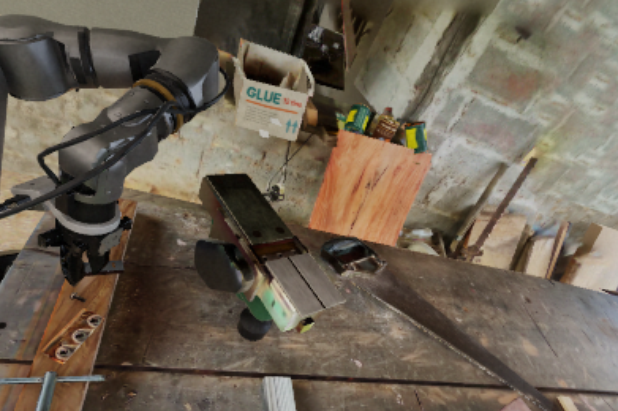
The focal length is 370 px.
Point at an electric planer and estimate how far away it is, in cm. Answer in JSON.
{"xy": [290, 294], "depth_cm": 45.6}
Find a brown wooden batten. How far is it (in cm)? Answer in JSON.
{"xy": [94, 285], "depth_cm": 51.9}
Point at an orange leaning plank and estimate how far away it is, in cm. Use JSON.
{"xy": [354, 206], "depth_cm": 176.0}
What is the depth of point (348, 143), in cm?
160.5
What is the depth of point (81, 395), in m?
0.418
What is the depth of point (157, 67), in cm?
40.9
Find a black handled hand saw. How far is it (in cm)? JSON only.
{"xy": [383, 286], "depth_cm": 77.7}
